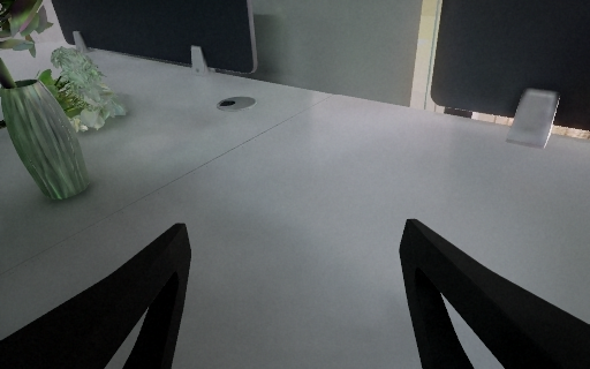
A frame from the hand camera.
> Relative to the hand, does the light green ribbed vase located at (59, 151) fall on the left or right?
left
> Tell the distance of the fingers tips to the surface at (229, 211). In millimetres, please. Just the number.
266
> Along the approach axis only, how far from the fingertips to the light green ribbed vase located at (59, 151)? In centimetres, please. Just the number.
25.1
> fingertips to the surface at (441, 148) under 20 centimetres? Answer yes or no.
no
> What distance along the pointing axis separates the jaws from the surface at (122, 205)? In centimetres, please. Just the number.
22.3
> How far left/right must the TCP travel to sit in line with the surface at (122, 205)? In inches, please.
7.1 left
